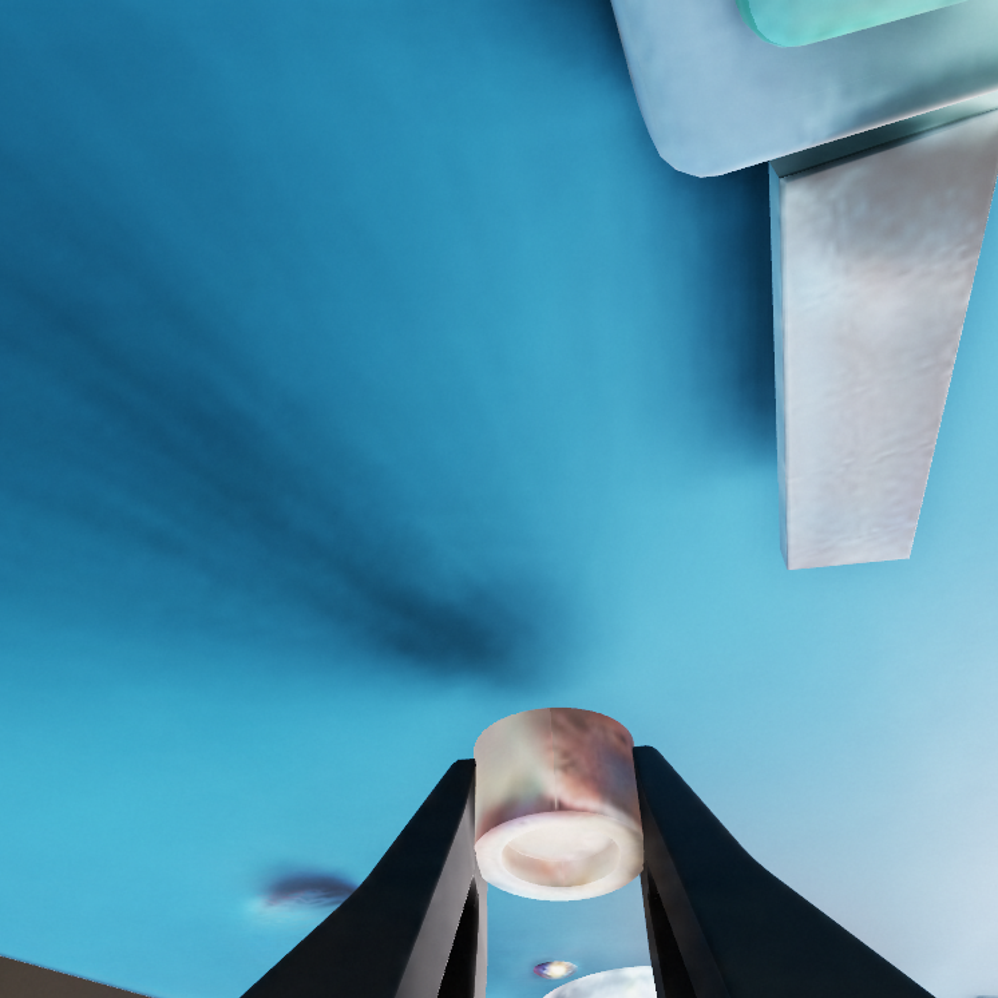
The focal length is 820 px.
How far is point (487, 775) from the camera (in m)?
0.103
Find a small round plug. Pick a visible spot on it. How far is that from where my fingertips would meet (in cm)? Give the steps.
Where the fingertips would meet: pixel (557, 788), depth ≈ 11.3 cm
Small round plug: pixel (526, 806), depth ≈ 9.7 cm
Ahead = object depth - fingertip depth = 9.7 - 11.3 = -1.6 cm
Right of the fingertips ≈ -0.4 cm
Down from the fingertips ≈ -0.3 cm
Straight-line distance = sqrt(ahead^2 + right^2 + down^2) = sqrt((-1.6)^2 + (-0.4)^2 + (-0.3)^2) = 1.7 cm
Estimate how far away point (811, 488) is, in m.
0.081
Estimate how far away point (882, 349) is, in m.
0.070
